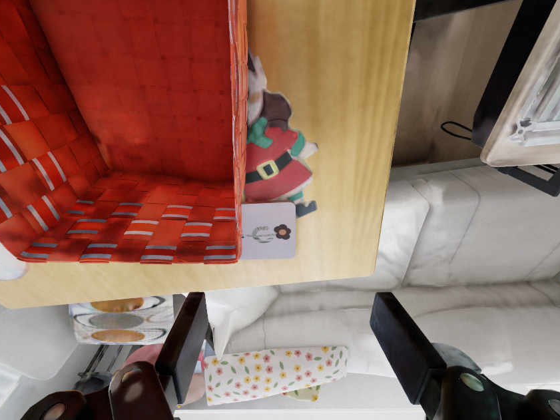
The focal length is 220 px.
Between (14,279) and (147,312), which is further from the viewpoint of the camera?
(147,312)

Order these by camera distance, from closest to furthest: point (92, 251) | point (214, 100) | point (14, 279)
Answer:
point (92, 251)
point (214, 100)
point (14, 279)

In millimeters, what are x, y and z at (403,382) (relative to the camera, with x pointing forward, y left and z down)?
(84, -47, 66)

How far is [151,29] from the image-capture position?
0.128m

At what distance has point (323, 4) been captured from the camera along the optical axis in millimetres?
127

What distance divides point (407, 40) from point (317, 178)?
94 mm

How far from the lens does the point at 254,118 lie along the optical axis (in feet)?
0.516

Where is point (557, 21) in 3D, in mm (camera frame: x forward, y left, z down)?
(349, -382, -258)

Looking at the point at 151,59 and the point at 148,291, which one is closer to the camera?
the point at 151,59

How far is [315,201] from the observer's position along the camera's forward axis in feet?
0.645

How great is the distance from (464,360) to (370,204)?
13.5 centimetres

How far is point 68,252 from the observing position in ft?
0.386

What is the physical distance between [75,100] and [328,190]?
0.192 meters

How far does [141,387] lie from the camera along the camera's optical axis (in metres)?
0.057

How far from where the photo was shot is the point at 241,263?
241 mm

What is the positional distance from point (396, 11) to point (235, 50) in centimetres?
11.6

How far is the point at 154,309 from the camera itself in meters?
0.982
